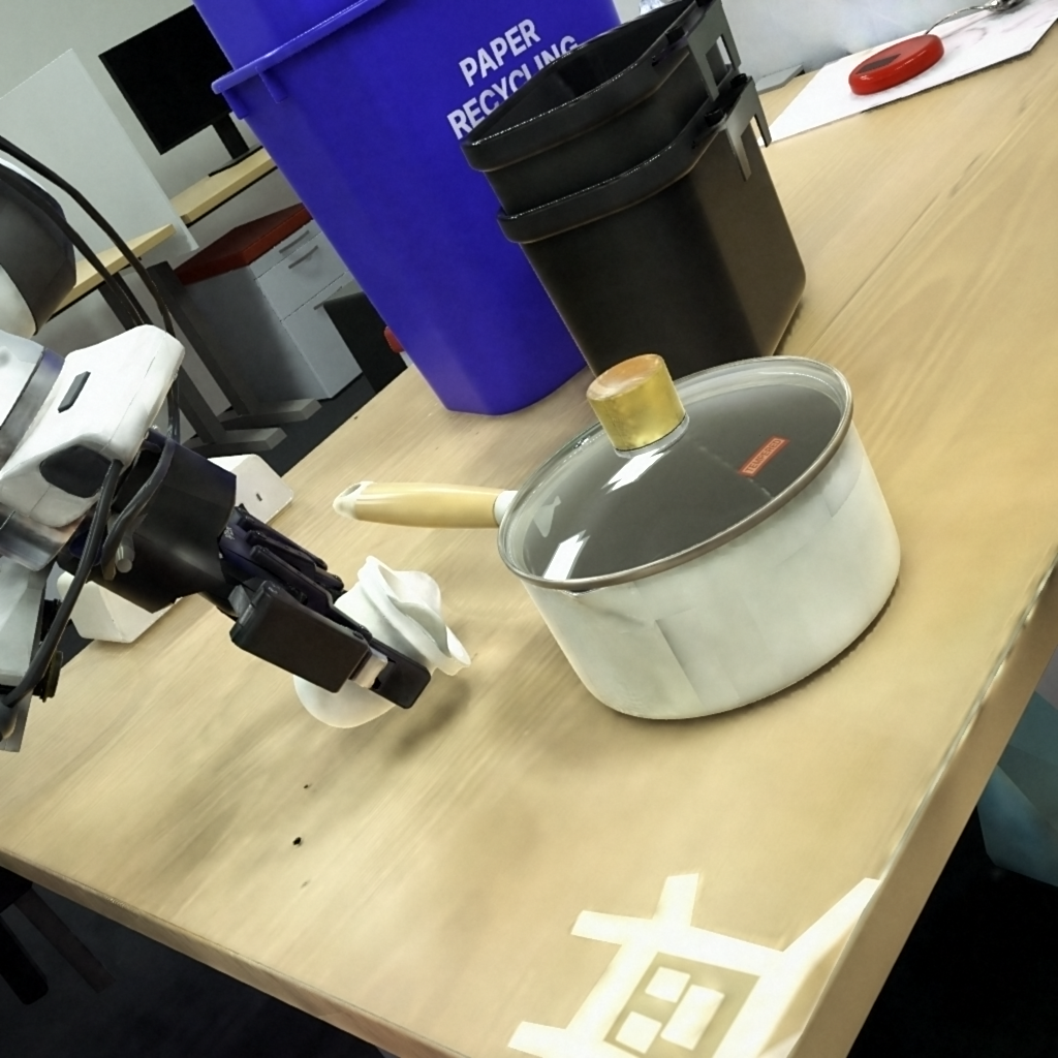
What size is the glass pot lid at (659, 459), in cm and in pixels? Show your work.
Real span ≈ 17.0 cm
Edges: (496, 541), (838, 370)
Apparent span = √((838 - 496)² + (541 - 370)²) = 382 px
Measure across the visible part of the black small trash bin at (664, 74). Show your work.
Real span ≈ 17.2 cm
Edges: (483, 173), (733, 37)
Apparent span = √((733 - 483)² + (173 - 37)²) = 285 px
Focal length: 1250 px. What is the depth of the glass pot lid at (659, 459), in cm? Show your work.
Depth = focal length · real span / apparent span = 1250 · 17.0 / 382 = 55.6 cm
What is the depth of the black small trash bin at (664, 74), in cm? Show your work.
Depth = focal length · real span / apparent span = 1250 · 17.2 / 285 = 75.4 cm
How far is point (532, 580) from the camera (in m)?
0.52
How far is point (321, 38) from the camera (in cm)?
80.7
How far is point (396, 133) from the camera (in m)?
0.84
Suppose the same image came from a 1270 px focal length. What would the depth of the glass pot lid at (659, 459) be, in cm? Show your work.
Depth = focal length · real span / apparent span = 1270 · 17.0 / 382 = 56.5 cm
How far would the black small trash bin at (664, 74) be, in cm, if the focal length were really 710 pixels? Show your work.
Depth = focal length · real span / apparent span = 710 · 17.2 / 285 = 42.8 cm
